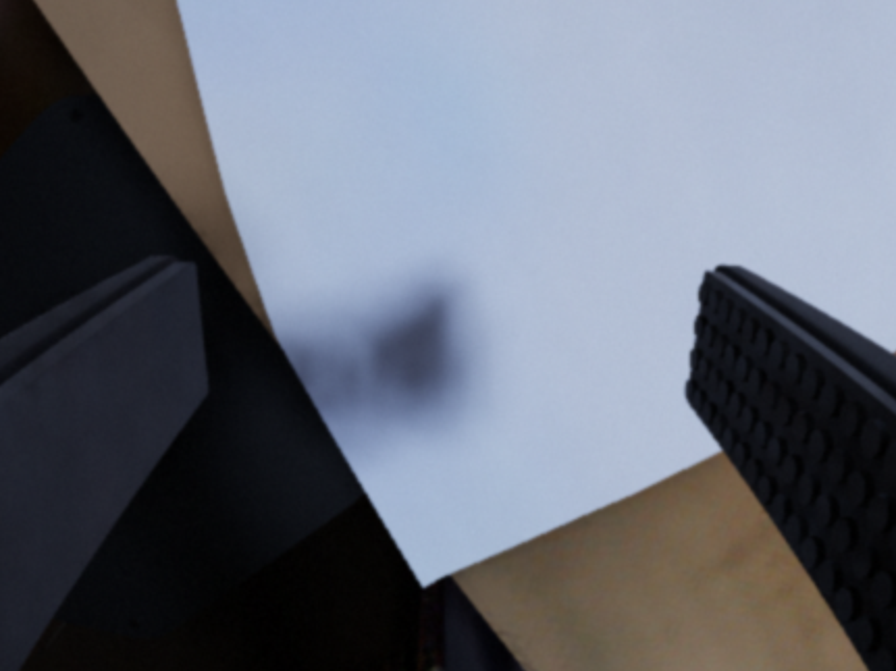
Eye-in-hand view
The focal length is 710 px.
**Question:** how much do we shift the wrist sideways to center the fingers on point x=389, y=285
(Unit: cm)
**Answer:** 1.7 centimetres to the left

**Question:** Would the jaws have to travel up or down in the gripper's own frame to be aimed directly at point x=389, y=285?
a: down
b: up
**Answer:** a

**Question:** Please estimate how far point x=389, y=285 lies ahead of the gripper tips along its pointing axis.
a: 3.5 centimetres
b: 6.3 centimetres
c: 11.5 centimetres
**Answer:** c

